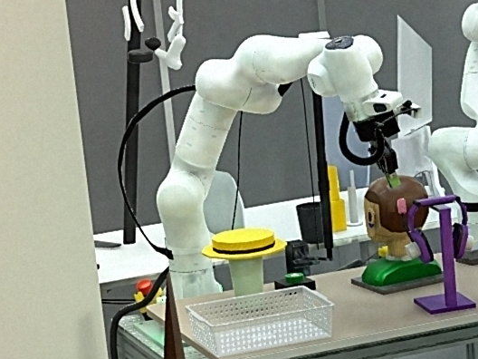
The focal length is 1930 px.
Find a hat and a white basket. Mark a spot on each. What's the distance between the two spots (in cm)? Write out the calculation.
Hat: at (229, 247), depth ≈ 449.8 cm
White basket: at (220, 342), depth ≈ 419.0 cm
Offset in the image plane ≈ 21.9 cm
Depth offset = 449.8 - 419.0 = 30.8 cm
Straight-line distance = √(offset in the image plane² + depth offset²) = √(21.9² + 30.8²) = 37.8 cm
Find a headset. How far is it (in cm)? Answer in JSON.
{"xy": [459, 242], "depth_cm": 443.0}
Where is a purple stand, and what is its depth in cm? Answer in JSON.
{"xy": [432, 303], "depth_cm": 446.6}
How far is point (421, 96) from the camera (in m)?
5.850
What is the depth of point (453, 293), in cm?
442.1
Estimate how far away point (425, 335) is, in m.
4.929
